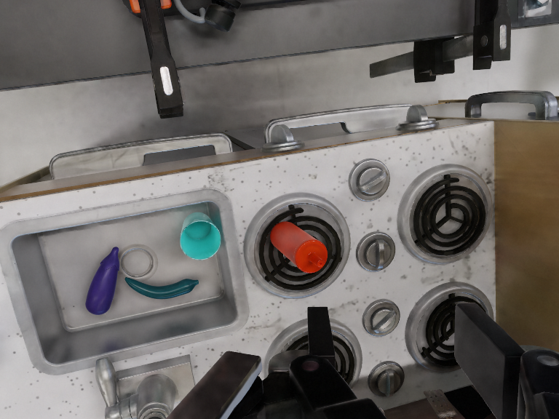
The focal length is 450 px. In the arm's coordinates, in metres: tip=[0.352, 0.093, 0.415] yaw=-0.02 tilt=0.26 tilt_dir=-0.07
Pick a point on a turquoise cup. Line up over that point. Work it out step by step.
Turquoise cup: pixel (194, 246)
Going straight down, the gripper lands at: (240, 174)
Offset right in the image ≈ -0.058 m
Offset up in the image ≈ -0.094 m
Image right, in the arm's axes = (cos(yaw), sin(yaw)) = (cos(-0.02), sin(-0.02)) = (1.000, -0.020)
Image up, in the arm's axes = (-sin(yaw), cos(yaw)) = (0.020, 1.000)
Move = offset right × image right + offset up × image up = -0.058 × (1.000, -0.020) + (-0.094) × (0.020, 1.000) = (-0.060, -0.093) m
Goal = tip + move = (0.352, 0.093) + (-0.060, -0.093) = (0.292, 0.000) m
Length of the move = √((-0.060)² + (-0.093)²) = 0.111 m
Lined up before moving (within 0.02 m)? 0.111 ≥ 0.02, so no
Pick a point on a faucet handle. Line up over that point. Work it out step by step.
Faucet handle: pixel (109, 379)
Going straight down, the gripper lands at: (240, 174)
Offset right in the image ≈ -0.166 m
Offset up in the image ≈ -0.213 m
Image right, in the arm's axes = (cos(yaw), sin(yaw)) = (cos(-0.02), sin(-0.02)) = (1.000, -0.020)
Image up, in the arm's axes = (-sin(yaw), cos(yaw)) = (0.020, 1.000)
Move = offset right × image right + offset up × image up = -0.166 × (1.000, -0.020) + (-0.213) × (0.020, 1.000) = (-0.170, -0.210) m
Goal = tip + move = (0.352, 0.093) + (-0.170, -0.210) = (0.182, -0.117) m
Length of the move = √((-0.170)² + (-0.210)²) = 0.270 m
Lined up before moving (within 0.02 m)? 0.270 ≥ 0.02, so no
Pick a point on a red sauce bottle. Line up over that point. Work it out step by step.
Red sauce bottle: pixel (300, 255)
Going straight down, the gripper lands at: (240, 174)
Offset right in the image ≈ 0.040 m
Offset up in the image ≈ -0.069 m
Image right, in the arm's axes = (cos(yaw), sin(yaw)) = (cos(-0.02), sin(-0.02)) = (1.000, -0.020)
Image up, in the arm's axes = (-sin(yaw), cos(yaw)) = (0.020, 1.000)
Move = offset right × image right + offset up × image up = 0.040 × (1.000, -0.020) + (-0.069) × (0.020, 1.000) = (0.039, -0.070) m
Goal = tip + move = (0.352, 0.093) + (0.039, -0.070) = (0.391, 0.023) m
Length of the move = √(0.039² + (-0.070)²) = 0.080 m
Lined up before moving (within 0.02 m)? 0.080 ≥ 0.02, so no
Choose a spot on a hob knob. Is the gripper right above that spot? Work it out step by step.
Hob knob: pixel (375, 255)
Going straight down, the gripper lands at: (240, 174)
Offset right in the image ≈ 0.164 m
Offset up in the image ≈ -0.116 m
Image right, in the arm's axes = (cos(yaw), sin(yaw)) = (cos(-0.02), sin(-0.02)) = (1.000, -0.020)
Image up, in the arm's axes = (-sin(yaw), cos(yaw)) = (0.020, 1.000)
Move = offset right × image right + offset up × image up = 0.164 × (1.000, -0.020) + (-0.116) × (0.020, 1.000) = (0.162, -0.119) m
Goal = tip + move = (0.352, 0.093) + (0.162, -0.119) = (0.514, -0.026) m
Length of the move = √(0.162² + (-0.119)²) = 0.201 m
Lined up (within 0.02 m)? 0.201 ≥ 0.02, so no
